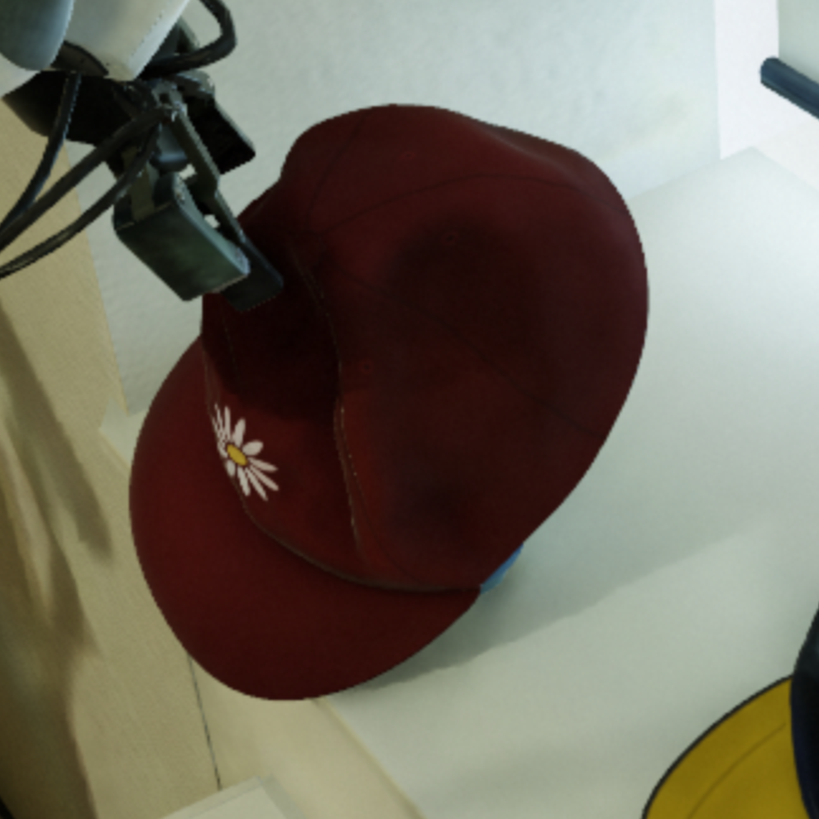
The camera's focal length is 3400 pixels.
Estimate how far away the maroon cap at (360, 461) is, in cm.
148.0
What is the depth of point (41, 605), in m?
2.020
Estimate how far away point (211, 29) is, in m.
1.542
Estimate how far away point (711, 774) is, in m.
1.318
